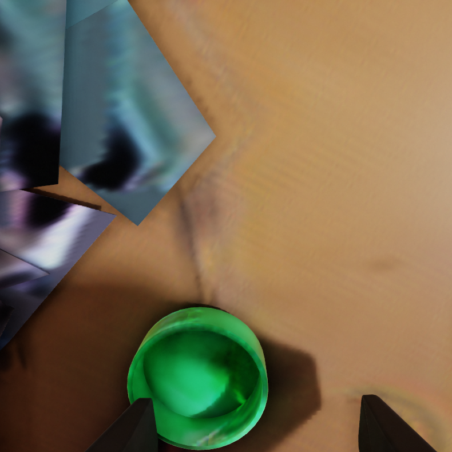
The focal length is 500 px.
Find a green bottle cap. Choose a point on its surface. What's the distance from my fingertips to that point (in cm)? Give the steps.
Where the fingertips would meet: at (256, 418), depth ≈ 10.6 cm
Green bottle cap: at (215, 375), depth ≈ 11.6 cm
Ahead = object depth − fingertip depth = 11.6 − 10.6 = 1.0 cm
Right of the fingertips ≈ -0.9 cm
Down from the fingertips ≈ -0.6 cm
Straight-line distance = √(ahead² + right² + down²) = √(1.0² + (-0.9)² + (-0.6)²) = 1.5 cm
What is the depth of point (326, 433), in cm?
12.1
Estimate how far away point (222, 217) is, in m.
0.109
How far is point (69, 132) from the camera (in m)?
0.103
